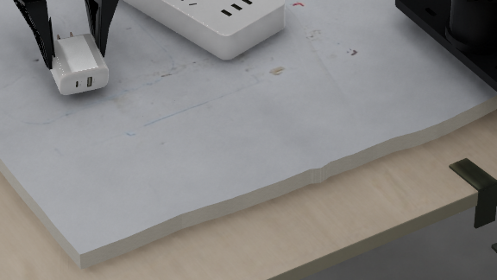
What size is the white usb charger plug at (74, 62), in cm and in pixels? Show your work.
Actual span ≈ 4.8 cm
Opposite edges: (52, 67), (102, 56)
Span in pixels = √((102 − 52)² + (67 − 56)²) = 51 px
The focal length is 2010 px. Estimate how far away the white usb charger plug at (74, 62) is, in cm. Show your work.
Distance from the camera = focal length × actual span / span in pixels = 2010 × 4.8 / 51 = 189.2 cm
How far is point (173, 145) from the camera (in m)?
1.829
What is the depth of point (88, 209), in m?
1.761
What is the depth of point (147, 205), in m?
1.763
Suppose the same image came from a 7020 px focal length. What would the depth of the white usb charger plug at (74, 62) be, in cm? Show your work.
Distance from the camera = focal length × actual span / span in pixels = 7020 × 4.8 / 51 = 660.7 cm
